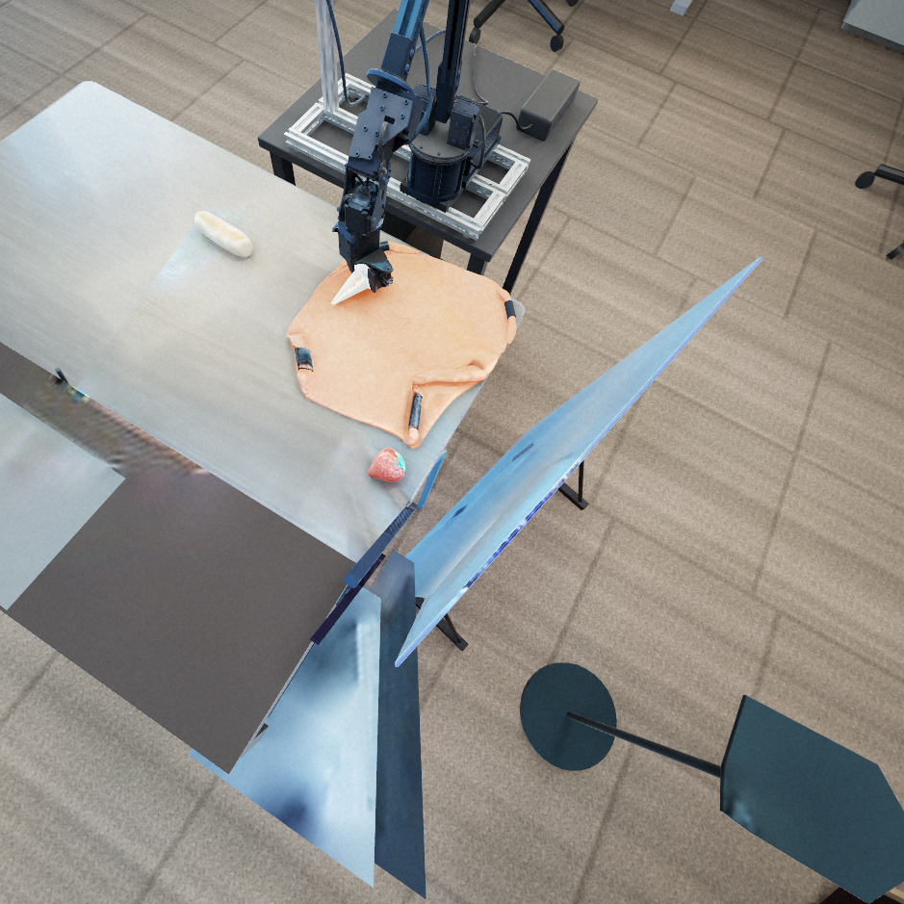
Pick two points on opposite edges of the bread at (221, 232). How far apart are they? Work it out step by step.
Physical span ≈ 9.3 cm
Edges: (194, 216), (252, 251)
Span in pixels = √((252 - 194)² + (251 - 216)²) = 68 px
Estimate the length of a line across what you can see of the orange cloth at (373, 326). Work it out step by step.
Physical span ≈ 26.9 cm
Edges: (311, 297), (484, 379)
Span in pixels = √((484 - 311)² + (379 - 297)²) = 191 px
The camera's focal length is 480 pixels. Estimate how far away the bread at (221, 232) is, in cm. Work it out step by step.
Distance = focal length · physical span / span in pixels = 480 · 9.3 / 68 = 65.6 cm
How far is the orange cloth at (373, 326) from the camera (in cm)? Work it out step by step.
Distance = focal length · physical span / span in pixels = 480 · 26.9 / 191 = 67.6 cm
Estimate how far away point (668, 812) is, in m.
1.15
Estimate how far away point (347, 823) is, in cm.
48.8
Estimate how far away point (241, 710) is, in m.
0.41
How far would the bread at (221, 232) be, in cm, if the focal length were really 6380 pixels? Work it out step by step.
Distance = focal length · physical span / span in pixels = 6380 · 9.3 / 68 = 872.6 cm
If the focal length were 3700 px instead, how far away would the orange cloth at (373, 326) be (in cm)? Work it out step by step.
Distance = focal length · physical span / span in pixels = 3700 · 26.9 / 191 = 521.1 cm
